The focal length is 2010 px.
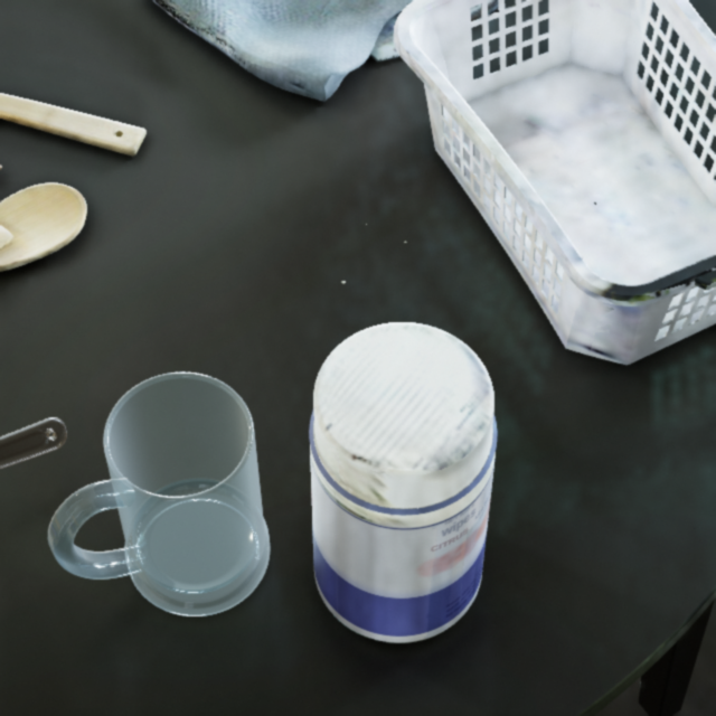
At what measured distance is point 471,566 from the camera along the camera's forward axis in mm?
1231

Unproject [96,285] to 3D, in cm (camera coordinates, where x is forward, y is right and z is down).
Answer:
(143.0, -18.6, -5.1)

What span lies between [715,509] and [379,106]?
0.41 metres

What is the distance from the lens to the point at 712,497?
1.33 meters

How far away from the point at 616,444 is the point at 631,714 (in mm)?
773

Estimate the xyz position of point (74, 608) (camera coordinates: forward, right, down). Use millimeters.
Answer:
(1292, -183, 161)

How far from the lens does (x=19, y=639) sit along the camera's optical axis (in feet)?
4.20

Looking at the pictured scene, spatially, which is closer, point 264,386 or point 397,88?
point 264,386

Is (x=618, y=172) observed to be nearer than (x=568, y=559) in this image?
No

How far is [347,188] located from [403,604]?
37.4 centimetres

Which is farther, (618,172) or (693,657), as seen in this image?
(693,657)

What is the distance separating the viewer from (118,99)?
5.004 feet

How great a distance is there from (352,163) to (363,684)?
1.367 ft

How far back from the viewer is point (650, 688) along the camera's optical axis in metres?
2.00

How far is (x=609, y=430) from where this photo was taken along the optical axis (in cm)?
136.0

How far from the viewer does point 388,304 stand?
1419mm

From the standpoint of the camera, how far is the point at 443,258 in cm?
144.0
